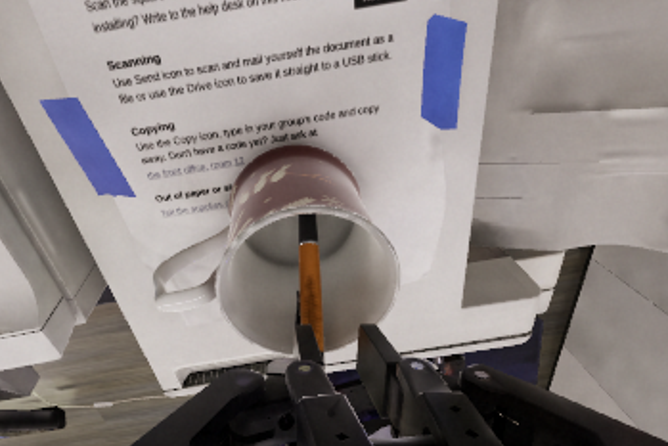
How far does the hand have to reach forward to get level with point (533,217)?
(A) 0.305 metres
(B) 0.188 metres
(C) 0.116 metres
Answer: B
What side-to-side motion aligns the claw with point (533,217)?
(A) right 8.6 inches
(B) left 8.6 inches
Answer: A
